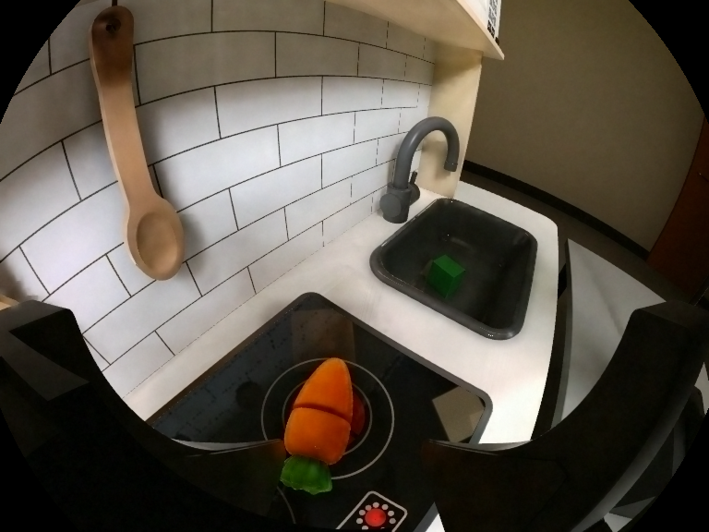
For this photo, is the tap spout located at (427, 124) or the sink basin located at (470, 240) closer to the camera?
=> the tap spout
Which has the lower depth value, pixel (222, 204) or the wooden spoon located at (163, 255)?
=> the wooden spoon located at (163, 255)
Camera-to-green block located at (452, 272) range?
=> ~309mm
